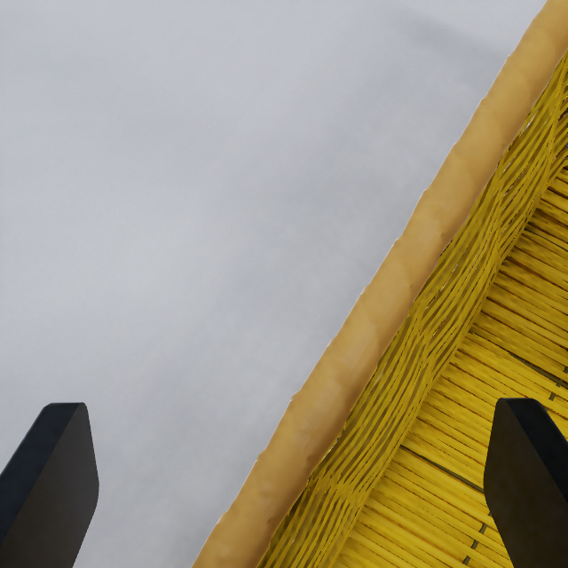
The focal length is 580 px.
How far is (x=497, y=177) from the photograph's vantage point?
0.170 meters

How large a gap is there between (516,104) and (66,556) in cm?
14.1

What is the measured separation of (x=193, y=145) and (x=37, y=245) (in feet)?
0.223

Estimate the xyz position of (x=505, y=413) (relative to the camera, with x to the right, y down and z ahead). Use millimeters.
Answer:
(36, 21, 94)

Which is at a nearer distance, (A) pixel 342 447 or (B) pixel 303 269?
(A) pixel 342 447

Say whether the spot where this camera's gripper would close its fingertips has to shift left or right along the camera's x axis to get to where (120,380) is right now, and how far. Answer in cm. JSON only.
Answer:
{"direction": "left", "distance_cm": 5.7}

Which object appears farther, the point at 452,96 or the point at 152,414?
the point at 452,96

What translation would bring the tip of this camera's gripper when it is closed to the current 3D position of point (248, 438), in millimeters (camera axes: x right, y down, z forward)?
(-13, 27, 88)

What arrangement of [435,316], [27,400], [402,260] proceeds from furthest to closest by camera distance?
[27,400], [435,316], [402,260]

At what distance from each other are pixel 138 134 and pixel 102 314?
0.071m

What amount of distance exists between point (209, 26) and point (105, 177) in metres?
0.076

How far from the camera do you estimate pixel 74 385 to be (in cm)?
19.8

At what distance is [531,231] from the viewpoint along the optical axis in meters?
0.213

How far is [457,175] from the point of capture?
0.145 metres

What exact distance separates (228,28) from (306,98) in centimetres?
4.4

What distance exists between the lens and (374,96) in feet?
0.756

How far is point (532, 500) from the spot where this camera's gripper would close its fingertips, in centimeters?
4.3

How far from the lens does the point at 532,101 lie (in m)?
0.152

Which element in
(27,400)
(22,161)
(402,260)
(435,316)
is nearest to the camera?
(402,260)

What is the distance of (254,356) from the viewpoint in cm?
20.3

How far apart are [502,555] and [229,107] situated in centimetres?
18.4

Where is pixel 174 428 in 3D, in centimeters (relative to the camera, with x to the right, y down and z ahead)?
(-3.7, 4.8, 19.6)

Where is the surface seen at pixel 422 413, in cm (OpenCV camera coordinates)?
(4.6, 4.3, 19.5)

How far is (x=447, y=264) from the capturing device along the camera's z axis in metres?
0.158

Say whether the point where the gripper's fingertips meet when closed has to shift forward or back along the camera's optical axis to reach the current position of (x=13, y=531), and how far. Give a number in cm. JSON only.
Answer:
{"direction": "back", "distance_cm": 3.6}

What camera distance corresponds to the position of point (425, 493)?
0.618 ft

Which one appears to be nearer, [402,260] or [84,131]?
[402,260]
